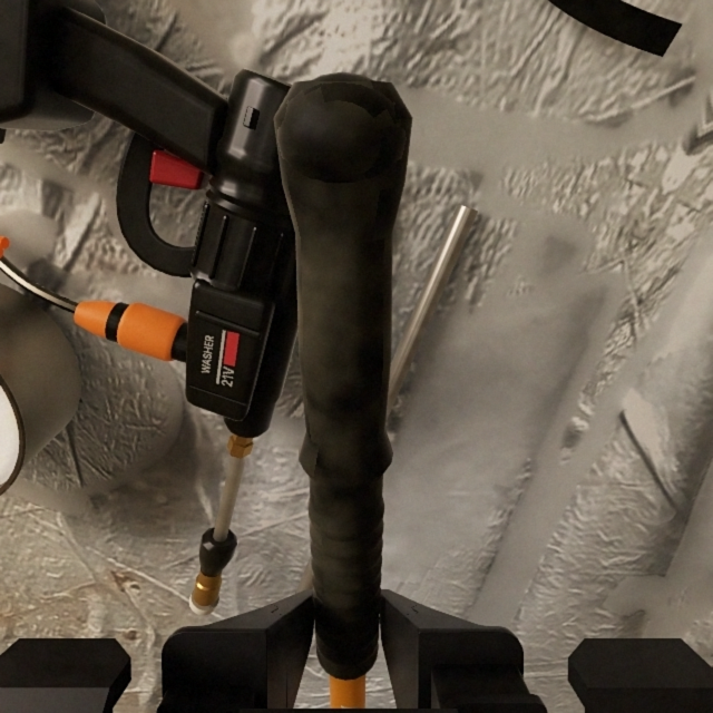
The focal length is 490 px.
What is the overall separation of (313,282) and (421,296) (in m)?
0.16

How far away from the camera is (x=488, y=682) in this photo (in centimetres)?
12.6

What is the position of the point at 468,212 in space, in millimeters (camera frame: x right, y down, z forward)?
(58, -75, 253)

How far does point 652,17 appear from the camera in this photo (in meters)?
0.21

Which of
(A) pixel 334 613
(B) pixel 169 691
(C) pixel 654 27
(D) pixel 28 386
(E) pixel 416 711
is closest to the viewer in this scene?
(E) pixel 416 711

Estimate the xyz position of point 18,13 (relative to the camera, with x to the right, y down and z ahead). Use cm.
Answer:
(-13.0, -13.1, 18.7)

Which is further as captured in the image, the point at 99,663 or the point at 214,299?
the point at 214,299

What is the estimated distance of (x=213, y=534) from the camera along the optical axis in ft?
1.06

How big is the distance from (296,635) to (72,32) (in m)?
0.25

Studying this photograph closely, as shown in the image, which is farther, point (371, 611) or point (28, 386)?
point (28, 386)

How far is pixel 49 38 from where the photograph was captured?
19.9 cm

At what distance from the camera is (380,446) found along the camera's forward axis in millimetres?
149

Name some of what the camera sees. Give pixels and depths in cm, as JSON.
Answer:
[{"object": "cordless pressure washer gun", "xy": [187, 132], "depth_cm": 21.4}, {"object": "hose", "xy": [30, 286], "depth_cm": 26.7}, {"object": "orange trekking pole", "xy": [340, 285], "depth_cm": 11.8}]

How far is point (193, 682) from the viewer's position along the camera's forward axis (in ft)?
0.44

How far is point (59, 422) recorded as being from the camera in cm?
29.6

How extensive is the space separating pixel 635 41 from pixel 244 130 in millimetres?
180

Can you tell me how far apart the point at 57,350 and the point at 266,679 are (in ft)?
0.77

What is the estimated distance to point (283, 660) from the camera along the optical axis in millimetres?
150
